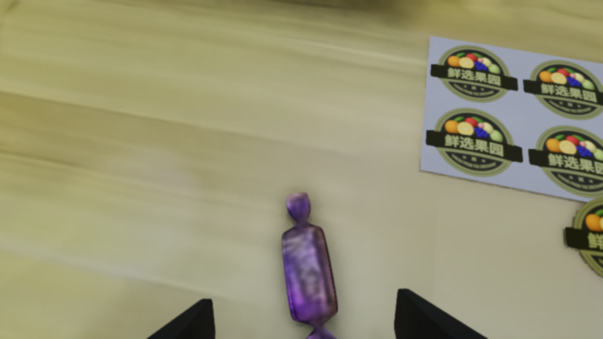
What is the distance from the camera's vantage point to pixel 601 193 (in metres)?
0.188

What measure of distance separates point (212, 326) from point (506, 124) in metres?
0.203

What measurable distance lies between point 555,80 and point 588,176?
0.228 feet

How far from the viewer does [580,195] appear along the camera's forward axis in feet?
0.614

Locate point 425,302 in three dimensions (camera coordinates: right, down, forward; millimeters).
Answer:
(30, 32, 81)

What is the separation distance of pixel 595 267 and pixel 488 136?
85 millimetres

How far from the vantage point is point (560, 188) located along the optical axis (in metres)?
0.189

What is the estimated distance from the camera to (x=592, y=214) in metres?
0.182

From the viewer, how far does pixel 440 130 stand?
205mm

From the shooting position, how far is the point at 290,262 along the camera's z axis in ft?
0.529

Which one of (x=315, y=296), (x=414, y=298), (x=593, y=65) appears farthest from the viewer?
(x=593, y=65)

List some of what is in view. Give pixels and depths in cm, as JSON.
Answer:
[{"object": "purple wrapped candy", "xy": [316, 297], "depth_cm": 15.4}, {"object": "label sheet", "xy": [504, 143], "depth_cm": 20.1}]

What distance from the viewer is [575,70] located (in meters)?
0.225

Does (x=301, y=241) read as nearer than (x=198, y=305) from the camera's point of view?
No

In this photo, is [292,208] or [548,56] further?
[548,56]

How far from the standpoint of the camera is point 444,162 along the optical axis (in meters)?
0.195

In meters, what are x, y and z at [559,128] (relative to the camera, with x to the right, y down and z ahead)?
(0.159, -0.025, 0.206)

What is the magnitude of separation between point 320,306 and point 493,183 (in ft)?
0.393
